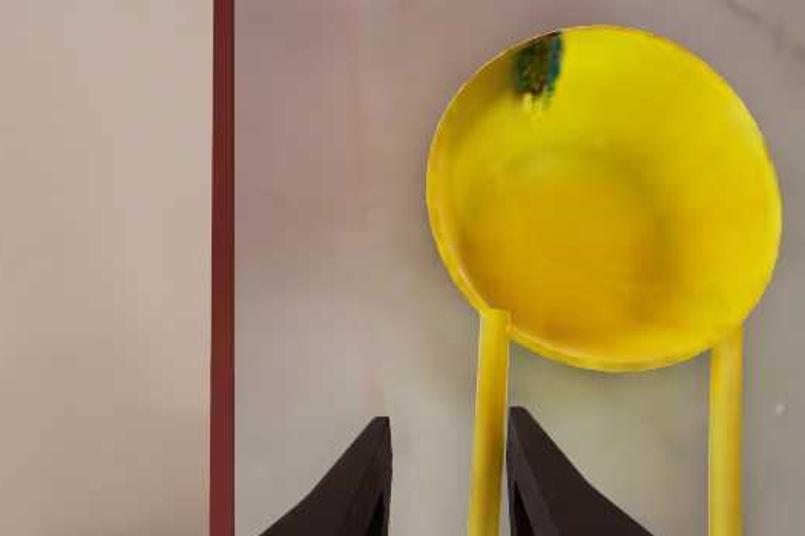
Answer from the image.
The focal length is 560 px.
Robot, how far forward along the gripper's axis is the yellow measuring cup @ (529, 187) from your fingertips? 7.8 cm in the pointing direction.
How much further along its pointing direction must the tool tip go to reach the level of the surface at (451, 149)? Roughly 5.3 cm ahead of the tips.
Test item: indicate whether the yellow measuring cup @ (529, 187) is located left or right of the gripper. That's right.
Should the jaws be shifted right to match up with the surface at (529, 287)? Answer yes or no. Yes
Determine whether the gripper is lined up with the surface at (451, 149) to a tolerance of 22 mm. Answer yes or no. No
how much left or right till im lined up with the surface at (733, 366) Maybe 6.2 cm right.
